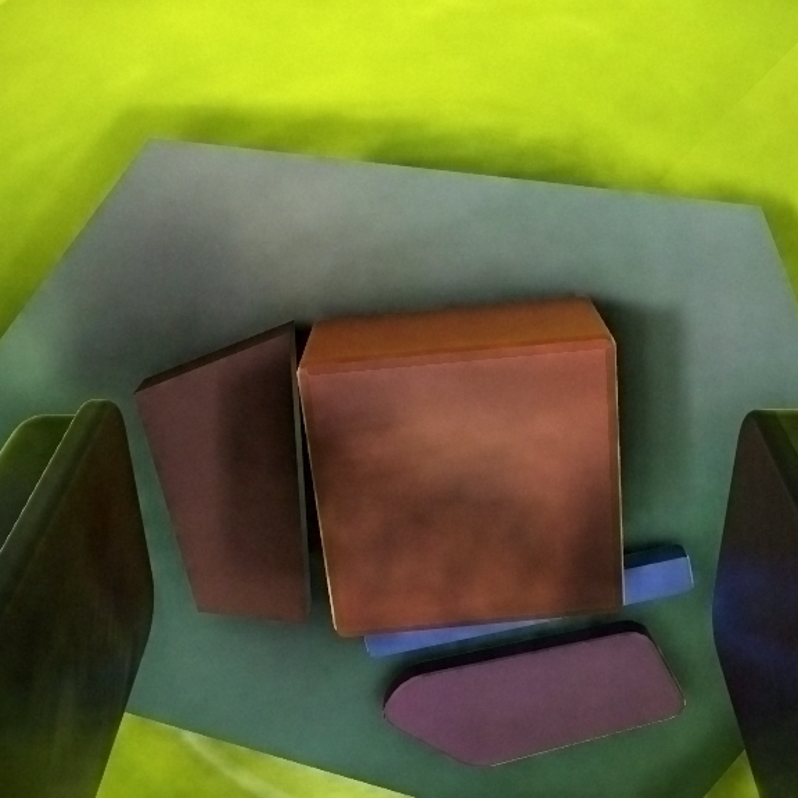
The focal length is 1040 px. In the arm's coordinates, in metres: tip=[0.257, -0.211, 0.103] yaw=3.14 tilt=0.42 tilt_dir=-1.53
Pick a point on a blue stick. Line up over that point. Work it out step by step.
Blue stick: at (664, 565)
Where the gripper would land: (437, 499)
Gap right in the image: about 0.021 m
Gap up in the image: about -0.010 m
Image right, in the arm's axes = (cos(yaw), sin(yaw)) = (cos(3.14), sin(3.14)) = (-1.000, 0.002)
Image up, in the arm's axes = (-sin(yaw), cos(yaw)) = (-0.002, -1.000)
Move = gap right * image right + gap up * image up = 0.021 * (-1.000, 0.002) + (-0.010) * (-0.002, -1.000) = (-0.021, 0.010) m
Goal = tip + move = (0.257, -0.211) + (-0.021, 0.010) = (0.236, -0.201) m
Length of the move = sqrt((-0.021)^2 + 0.010^2) = 0.023 m
Already lined up (within 0.02 m)? 0.023 >= 0.02, so no
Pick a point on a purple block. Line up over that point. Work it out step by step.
Purple block: at (525, 714)
Where the gripper would land: (437, 499)
Gap right in the image: about 0.008 m
Gap up in the image: about -0.026 m
Image right, in the arm's axes = (cos(yaw), sin(yaw)) = (cos(3.14), sin(3.14)) = (-1.000, 0.002)
Image up, in the arm's axes = (-sin(yaw), cos(yaw)) = (-0.002, -1.000)
Move = gap right * image right + gap up * image up = 0.008 * (-1.000, 0.002) + (-0.026) * (-0.002, -1.000) = (-0.008, 0.026) m
Goal = tip + move = (0.257, -0.211) + (-0.008, 0.026) = (0.249, -0.185) m
Length of the move = sqrt((-0.008)^2 + 0.026^2) = 0.027 m
Already lined up (within 0.02 m)? 0.027 >= 0.02, so no
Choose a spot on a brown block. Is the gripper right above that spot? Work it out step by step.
Brown block: at (251, 405)
Where the gripper would land: (437, 499)
Gap right in the image: about -0.017 m
Gap up in the image: about 0.007 m
Image right, in the arm's axes = (cos(yaw), sin(yaw)) = (cos(3.14), sin(3.14)) = (-1.000, 0.002)
Image up, in the arm's axes = (-sin(yaw), cos(yaw)) = (-0.002, -1.000)
Move = gap right * image right + gap up * image up = -0.017 * (-1.000, 0.002) + 0.007 * (-0.002, -1.000) = (0.017, -0.007) m
Goal = tip + move = (0.257, -0.211) + (0.017, -0.007) = (0.274, -0.218) m
Length of the move = sqrt(0.017^2 + (-0.007)^2) = 0.018 m
Lined up (within 0.02 m)? 0.018 < 0.02, so yes
